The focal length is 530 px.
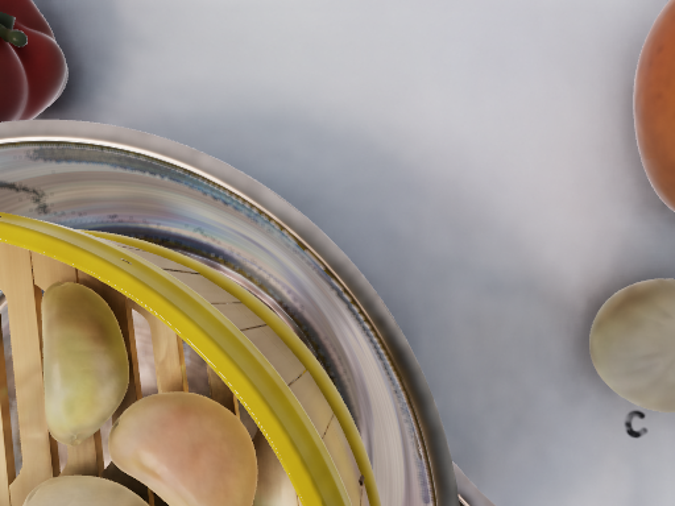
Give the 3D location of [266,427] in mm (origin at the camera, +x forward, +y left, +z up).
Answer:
(112, 15, -36)

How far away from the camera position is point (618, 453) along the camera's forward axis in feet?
0.762

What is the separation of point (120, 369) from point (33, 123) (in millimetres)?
91

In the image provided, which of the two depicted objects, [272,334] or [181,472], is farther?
[272,334]

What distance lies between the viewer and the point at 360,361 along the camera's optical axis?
220 millimetres

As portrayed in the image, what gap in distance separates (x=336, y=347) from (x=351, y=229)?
0.053m

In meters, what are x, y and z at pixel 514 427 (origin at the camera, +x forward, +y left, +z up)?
(0.236, -0.078, -0.077)

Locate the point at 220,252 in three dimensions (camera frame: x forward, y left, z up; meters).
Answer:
(0.240, 0.052, 0.000)

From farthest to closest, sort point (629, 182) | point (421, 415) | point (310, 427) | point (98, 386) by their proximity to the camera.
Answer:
point (629, 182), point (421, 415), point (98, 386), point (310, 427)

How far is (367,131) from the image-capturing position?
24.2 cm

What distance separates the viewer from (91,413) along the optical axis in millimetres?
145

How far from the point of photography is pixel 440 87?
24.0 cm

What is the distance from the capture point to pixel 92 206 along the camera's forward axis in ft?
0.758

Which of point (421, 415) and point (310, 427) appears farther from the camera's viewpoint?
point (421, 415)

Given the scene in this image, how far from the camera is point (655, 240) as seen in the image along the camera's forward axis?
0.232m

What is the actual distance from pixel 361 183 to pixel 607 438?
0.155m

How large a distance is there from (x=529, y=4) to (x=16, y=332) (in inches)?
9.37

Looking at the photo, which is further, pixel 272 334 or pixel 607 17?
pixel 607 17

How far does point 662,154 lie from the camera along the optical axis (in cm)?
19.8

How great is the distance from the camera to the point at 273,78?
24.6 cm

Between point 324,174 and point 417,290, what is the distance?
0.220 feet

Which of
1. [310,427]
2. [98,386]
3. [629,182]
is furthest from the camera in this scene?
[629,182]

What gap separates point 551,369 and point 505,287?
0.041 metres
